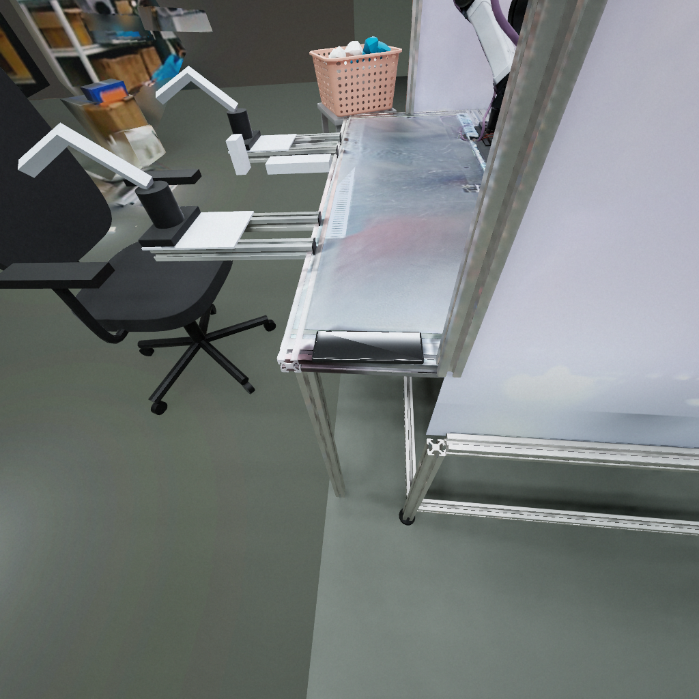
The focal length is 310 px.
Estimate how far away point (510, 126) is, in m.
0.189
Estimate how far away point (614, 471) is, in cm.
102.1
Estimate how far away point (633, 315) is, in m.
0.305
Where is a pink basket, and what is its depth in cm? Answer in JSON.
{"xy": [319, 65], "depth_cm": 116.9}
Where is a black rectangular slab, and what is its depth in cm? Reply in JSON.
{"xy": [380, 353], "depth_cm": 41.4}
